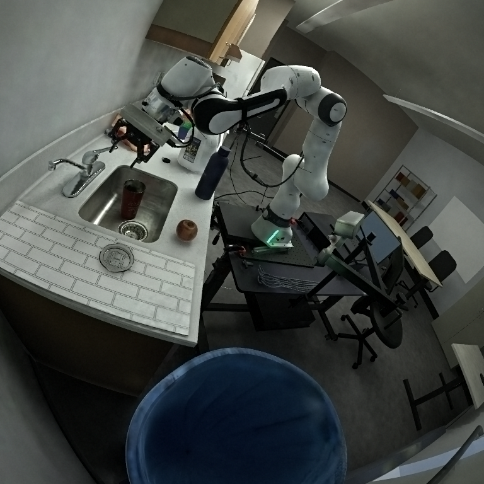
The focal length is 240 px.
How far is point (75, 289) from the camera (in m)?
0.426
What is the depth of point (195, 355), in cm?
133.1
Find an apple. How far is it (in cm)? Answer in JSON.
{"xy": [183, 228], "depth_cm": 67.6}
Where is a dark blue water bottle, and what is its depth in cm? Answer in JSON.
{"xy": [217, 161], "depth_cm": 83.1}
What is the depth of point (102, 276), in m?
0.485
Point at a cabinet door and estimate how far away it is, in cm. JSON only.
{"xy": [210, 57], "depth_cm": 89.0}
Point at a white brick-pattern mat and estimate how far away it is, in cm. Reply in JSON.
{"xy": [158, 286], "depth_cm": 54.9}
